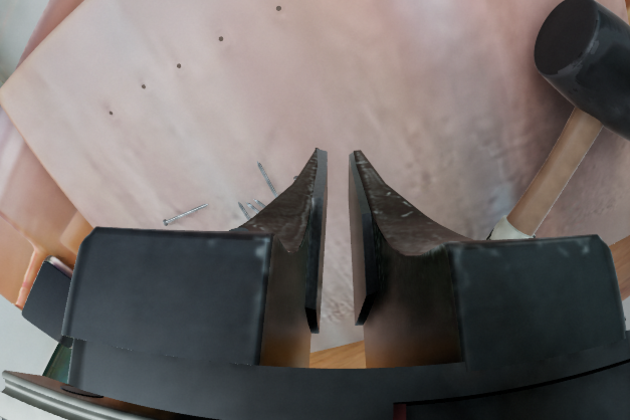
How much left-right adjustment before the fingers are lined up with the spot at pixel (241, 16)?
4.6 cm to the left
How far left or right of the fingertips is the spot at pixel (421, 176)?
5.4 cm to the right
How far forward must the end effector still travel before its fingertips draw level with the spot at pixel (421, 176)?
Roughly 3.0 cm
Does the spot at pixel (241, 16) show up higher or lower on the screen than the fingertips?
Higher
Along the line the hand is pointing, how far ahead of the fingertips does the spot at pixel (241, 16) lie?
Roughly 7.3 cm
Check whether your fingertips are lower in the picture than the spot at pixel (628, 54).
Yes
